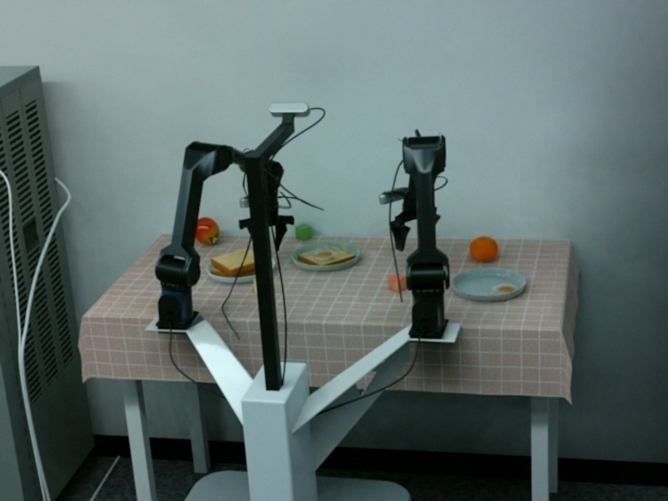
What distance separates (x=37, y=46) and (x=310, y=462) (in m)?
1.464

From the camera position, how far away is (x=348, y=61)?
339.8 cm

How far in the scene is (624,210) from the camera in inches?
133.32

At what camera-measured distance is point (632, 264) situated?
3.436 metres

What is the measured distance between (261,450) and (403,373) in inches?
17.70

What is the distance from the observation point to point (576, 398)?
3610mm

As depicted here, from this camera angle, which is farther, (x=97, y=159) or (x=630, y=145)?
(x=97, y=159)

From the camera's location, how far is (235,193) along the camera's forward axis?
360.4 centimetres

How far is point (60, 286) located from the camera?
3646 millimetres

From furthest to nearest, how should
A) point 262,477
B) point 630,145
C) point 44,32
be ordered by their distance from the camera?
point 44,32 > point 630,145 > point 262,477

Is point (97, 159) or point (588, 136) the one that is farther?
point (97, 159)

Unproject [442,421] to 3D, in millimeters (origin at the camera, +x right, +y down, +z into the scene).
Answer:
(317, 498, 3726)

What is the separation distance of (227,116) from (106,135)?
36.8cm

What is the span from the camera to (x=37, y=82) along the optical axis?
11.437 ft

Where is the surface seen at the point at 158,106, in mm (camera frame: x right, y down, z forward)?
(-487, -400, 3559)

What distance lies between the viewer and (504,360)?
2.958 meters

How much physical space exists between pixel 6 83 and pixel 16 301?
57.2 cm
